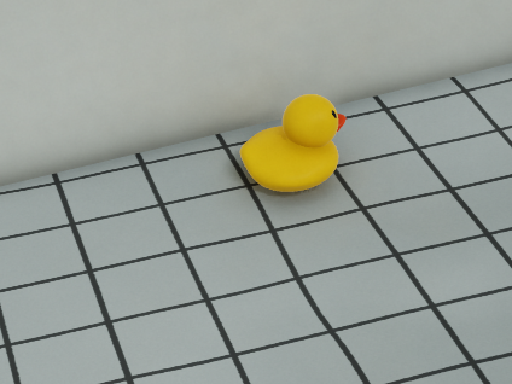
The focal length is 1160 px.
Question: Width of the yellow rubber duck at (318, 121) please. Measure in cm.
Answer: approximately 5.4 centimetres

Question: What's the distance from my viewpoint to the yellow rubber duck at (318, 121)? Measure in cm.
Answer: approximately 58.0 centimetres

